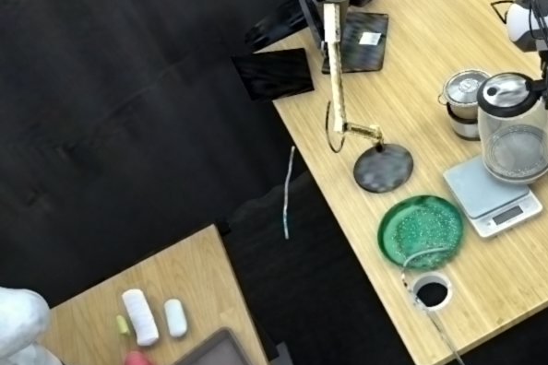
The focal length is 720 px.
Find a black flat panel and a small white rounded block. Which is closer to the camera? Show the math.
Black flat panel: at (295, 77), depth ≈ 201.6 cm
Small white rounded block: at (178, 320), depth ≈ 166.3 cm
Compare the depths: 166.3 < 201.6
Closer to the camera: small white rounded block
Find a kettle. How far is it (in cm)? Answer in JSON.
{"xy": [513, 109], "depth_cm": 142.0}
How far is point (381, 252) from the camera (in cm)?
157.9
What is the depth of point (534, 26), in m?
1.129
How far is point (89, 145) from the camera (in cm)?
228.6
